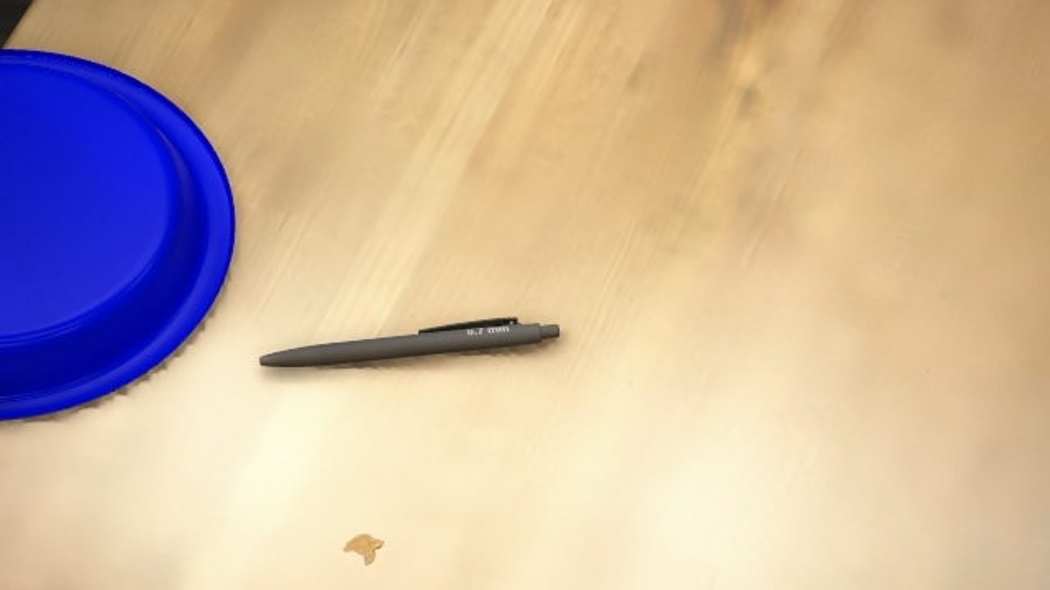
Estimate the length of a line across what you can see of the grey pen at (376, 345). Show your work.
Real size ≈ 13.7 cm
Endpoints: (259, 358), (559, 326)
Apparent size = √((559 − 259)² + (358 − 326)²) = 302 px
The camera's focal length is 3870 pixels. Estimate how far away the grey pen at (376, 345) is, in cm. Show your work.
Depth = focal length × real size / apparent size = 3870 × 13.7 / 302 = 175.6 cm
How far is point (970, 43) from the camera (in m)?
1.900
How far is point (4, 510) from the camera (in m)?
1.707
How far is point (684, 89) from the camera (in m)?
1.875
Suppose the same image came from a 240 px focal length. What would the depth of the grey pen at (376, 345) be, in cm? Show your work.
Depth = focal length × real size / apparent size = 240 × 13.7 / 302 = 10.9 cm
